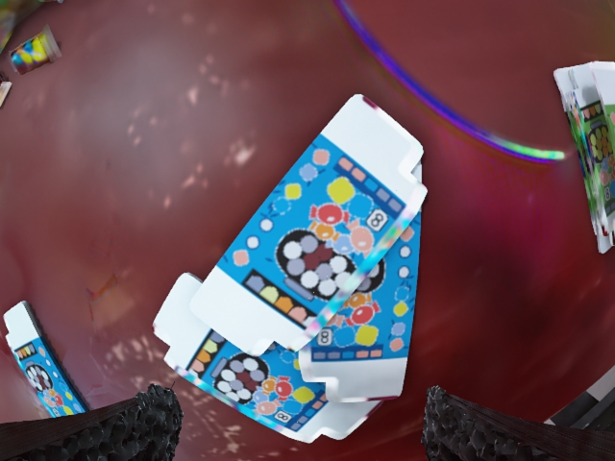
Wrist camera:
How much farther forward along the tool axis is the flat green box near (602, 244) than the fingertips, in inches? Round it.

Close to 3 in.

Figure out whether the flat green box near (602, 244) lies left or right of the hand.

For the flat green box near (602, 244), it's right.

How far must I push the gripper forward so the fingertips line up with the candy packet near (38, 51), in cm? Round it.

6 cm more.

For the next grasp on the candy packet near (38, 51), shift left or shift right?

Looks like left.

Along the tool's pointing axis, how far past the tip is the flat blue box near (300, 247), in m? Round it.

0.07 m ahead.

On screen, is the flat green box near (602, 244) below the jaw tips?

No.

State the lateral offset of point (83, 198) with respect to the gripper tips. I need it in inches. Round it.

About 5 in to the left.

